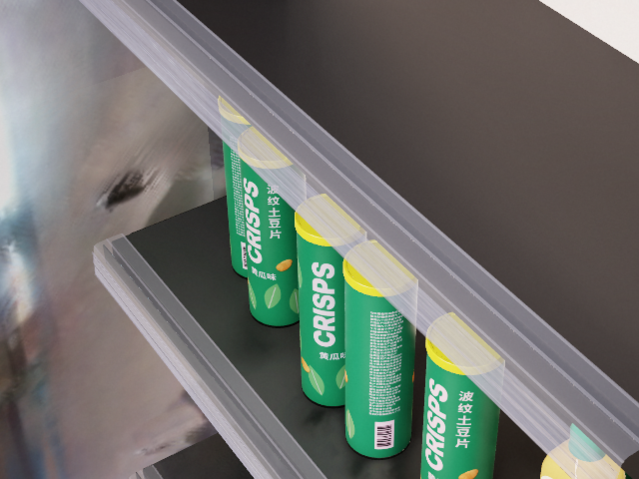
1. what is distance of the spot at x=314, y=286 to the camera
A) 4 feet
B) 3 feet
A
2. Find the depth of the spot at x=371, y=430.
A) 23 feet
B) 7 feet
C) 4 feet
D) 13 feet
C
3. What's the z-distance of the spot at x=344, y=65 from the camera?
A) 4 feet
B) 5 feet
A
4. how far between the spot at x=285, y=396 and the spot at x=452, y=434
No need to be exact.
1 foot
5. Which has the larger depth value, the spot at x=276, y=201 or the spot at x=452, y=434?
A) the spot at x=276, y=201
B) the spot at x=452, y=434
A
6. need distance the spot at x=344, y=65 to the spot at x=314, y=286
A) 1 foot
B) 2 feet
A
